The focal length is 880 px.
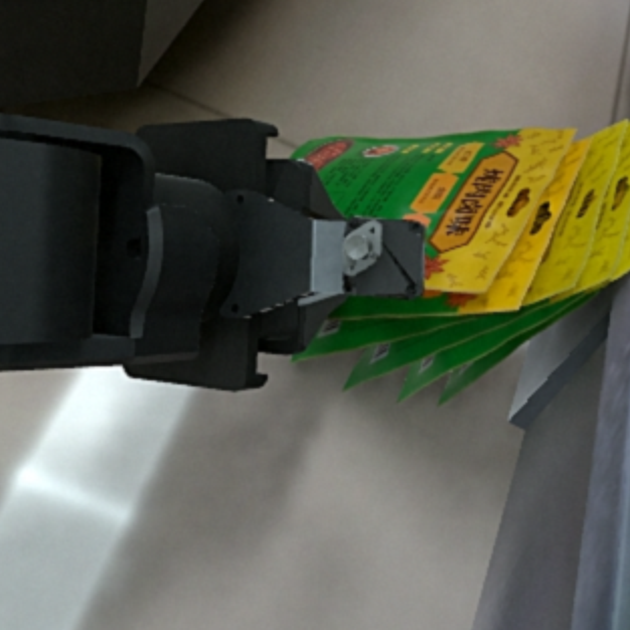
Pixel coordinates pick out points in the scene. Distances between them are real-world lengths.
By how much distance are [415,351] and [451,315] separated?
0.171 ft

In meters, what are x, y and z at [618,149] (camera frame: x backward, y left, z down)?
(-0.414, -0.150, -0.082)

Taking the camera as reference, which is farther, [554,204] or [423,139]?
[423,139]

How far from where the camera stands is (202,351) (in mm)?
342

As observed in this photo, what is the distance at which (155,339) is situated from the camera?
0.298 m

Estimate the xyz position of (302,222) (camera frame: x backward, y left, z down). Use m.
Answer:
(-0.309, 0.004, -0.033)

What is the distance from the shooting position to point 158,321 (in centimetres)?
29.8

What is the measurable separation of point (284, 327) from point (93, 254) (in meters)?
0.087

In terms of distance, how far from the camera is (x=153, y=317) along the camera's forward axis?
296 mm

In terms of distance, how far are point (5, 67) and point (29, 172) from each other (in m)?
0.235

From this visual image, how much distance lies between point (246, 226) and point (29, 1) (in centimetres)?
19.7

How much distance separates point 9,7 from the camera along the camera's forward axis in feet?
1.410

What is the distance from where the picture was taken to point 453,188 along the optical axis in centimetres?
44.0

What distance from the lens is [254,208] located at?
0.322m

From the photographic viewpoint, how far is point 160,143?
1.162 ft
